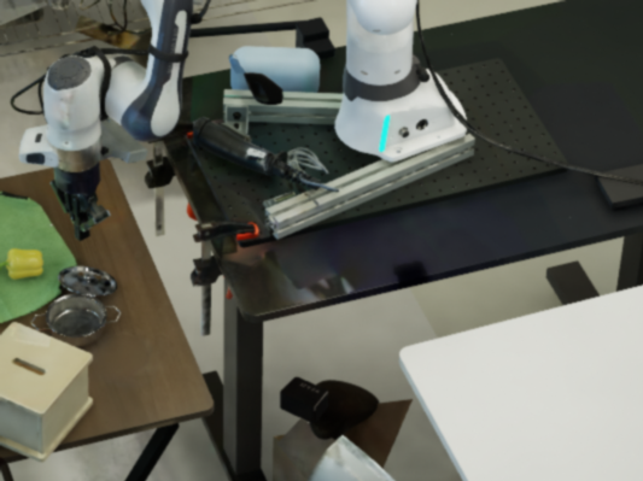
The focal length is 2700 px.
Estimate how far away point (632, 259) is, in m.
5.086
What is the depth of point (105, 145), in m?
4.360
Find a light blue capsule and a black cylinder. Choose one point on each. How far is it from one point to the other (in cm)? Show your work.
Light blue capsule: at (245, 66), depth ≈ 467.5 cm
Black cylinder: at (204, 132), depth ≈ 458.4 cm
Difference across the image ≈ 13.3 cm
Depth difference = 467.5 − 458.4 = 9.1 cm
Distance = √(difference across the image² + depth difference²) = √(13.3² + 9.1²) = 16.1 cm
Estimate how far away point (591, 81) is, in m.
4.818
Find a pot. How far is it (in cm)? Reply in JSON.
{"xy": [70, 320], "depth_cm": 443.1}
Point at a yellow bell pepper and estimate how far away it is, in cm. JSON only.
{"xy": [19, 264], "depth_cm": 446.1}
